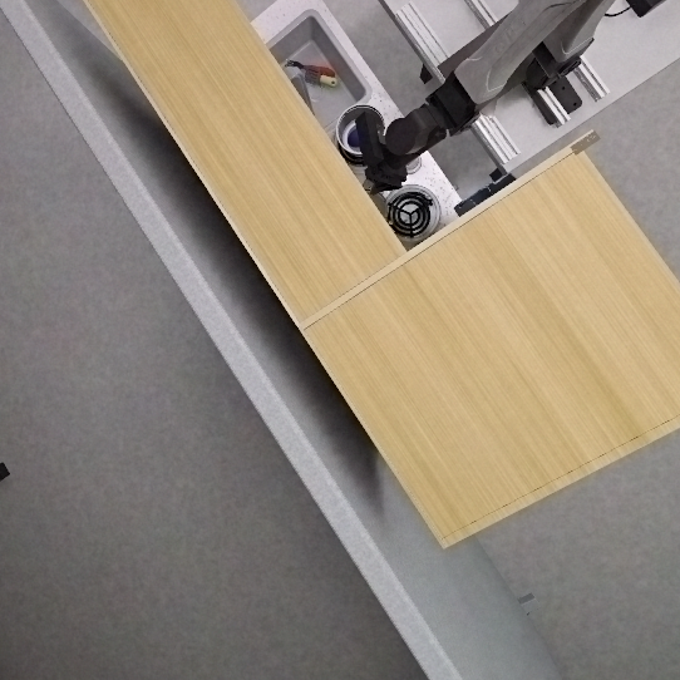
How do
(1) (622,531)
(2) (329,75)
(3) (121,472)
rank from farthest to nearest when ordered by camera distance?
(3) (121,472)
(1) (622,531)
(2) (329,75)

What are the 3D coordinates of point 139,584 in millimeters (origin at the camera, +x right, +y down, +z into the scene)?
(-927, 1096, 1744)

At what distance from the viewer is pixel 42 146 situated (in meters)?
1.477

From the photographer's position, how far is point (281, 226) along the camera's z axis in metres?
0.444

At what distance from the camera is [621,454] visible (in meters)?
0.461

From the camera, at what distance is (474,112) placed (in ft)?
1.929

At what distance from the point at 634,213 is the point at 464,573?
4.346 feet

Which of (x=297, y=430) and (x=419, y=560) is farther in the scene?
(x=419, y=560)

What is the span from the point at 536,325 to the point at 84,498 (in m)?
2.032

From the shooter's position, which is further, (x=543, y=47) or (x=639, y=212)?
(x=639, y=212)

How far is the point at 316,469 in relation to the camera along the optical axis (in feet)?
1.701

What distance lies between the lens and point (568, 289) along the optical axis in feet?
1.437

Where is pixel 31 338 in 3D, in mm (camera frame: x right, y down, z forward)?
(-1442, -15, 1610)

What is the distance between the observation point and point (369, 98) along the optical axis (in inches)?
32.54

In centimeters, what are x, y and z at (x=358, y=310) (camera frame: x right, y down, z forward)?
(1.8, -3.9, 45.5)

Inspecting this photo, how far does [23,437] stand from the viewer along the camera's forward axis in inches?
66.25

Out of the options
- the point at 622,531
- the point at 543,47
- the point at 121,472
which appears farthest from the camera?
the point at 121,472

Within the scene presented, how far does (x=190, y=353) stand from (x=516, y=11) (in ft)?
4.913

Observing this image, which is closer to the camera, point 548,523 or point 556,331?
point 556,331

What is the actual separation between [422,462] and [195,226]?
487 millimetres

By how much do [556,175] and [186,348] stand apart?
1.484 m

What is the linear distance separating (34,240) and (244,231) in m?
1.719

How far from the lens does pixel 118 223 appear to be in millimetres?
1509
